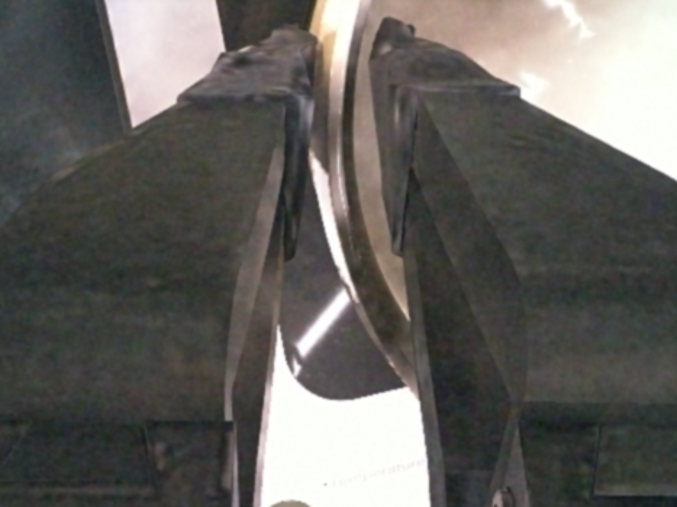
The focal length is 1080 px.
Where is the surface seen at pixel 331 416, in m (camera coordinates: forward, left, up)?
(0.219, 0.001, -0.033)

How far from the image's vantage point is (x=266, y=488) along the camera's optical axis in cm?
22.0

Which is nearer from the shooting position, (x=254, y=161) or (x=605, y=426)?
(x=605, y=426)

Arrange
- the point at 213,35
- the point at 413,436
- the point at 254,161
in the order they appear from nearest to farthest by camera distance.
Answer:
the point at 254,161 < the point at 213,35 < the point at 413,436

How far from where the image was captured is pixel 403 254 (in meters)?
0.133

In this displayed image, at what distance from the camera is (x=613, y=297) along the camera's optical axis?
75 mm

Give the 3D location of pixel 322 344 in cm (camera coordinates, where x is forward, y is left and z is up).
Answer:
(21.5, 0.3, -1.8)

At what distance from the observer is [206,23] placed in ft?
0.650

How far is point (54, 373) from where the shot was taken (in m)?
0.073

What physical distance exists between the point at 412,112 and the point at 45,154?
13.2 cm

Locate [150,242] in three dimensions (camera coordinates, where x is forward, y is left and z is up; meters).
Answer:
(0.081, 0.014, 0.001)

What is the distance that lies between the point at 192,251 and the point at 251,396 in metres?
0.035

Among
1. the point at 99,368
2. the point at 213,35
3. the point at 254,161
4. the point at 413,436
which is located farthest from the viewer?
the point at 413,436

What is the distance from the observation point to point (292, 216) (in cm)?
12.8

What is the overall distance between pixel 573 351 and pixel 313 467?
0.153 m

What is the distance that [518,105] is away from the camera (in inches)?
4.43

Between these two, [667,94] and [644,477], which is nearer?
[644,477]

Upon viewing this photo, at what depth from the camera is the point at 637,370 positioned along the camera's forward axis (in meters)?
0.074

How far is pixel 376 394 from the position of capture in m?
0.220

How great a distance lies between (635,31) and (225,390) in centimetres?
14.6

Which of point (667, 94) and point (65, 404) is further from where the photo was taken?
point (667, 94)

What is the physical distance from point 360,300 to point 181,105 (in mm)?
39
